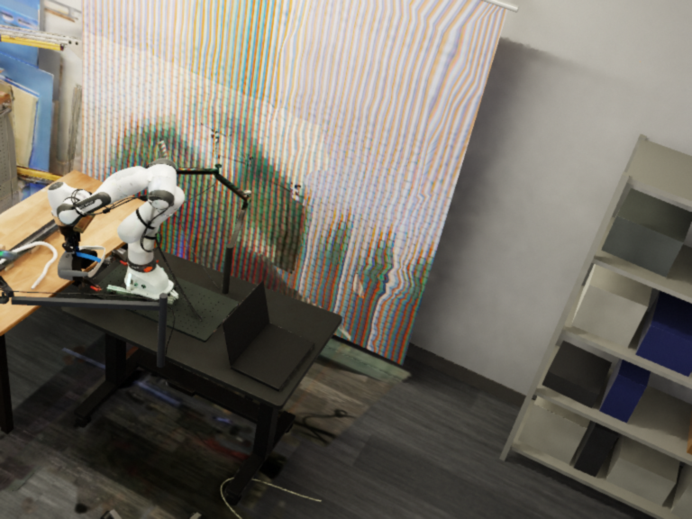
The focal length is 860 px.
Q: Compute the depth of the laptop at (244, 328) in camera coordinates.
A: About 373 centimetres
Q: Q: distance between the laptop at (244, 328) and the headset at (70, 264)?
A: About 81 centimetres
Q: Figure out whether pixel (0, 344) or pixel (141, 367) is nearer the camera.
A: Pixel (0, 344)
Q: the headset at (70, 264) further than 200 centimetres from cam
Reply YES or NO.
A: YES
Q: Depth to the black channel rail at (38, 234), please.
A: About 415 centimetres
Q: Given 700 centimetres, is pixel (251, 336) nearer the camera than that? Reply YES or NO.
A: YES
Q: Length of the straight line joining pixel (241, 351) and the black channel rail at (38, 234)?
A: About 122 centimetres
